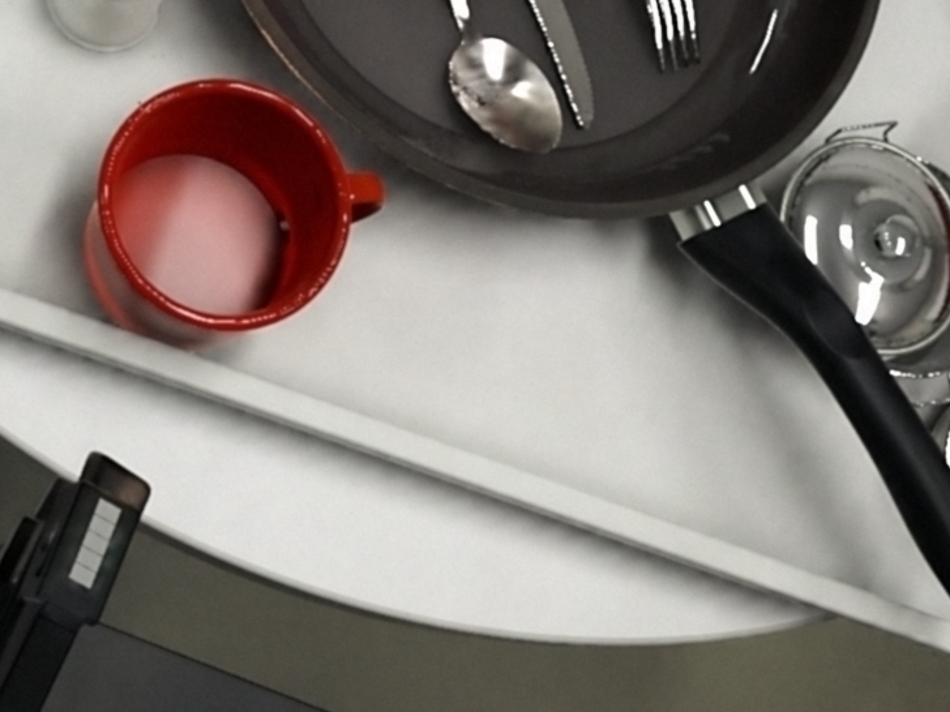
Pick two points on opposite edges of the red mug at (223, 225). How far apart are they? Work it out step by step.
Actual span ≈ 9.0 cm
Endpoints: (109, 143), (317, 294)
Span in the image = √((317 − 109)² + (294 − 143)²) = 257 px
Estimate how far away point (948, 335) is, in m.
0.757
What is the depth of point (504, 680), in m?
1.420
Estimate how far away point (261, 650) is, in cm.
136.7
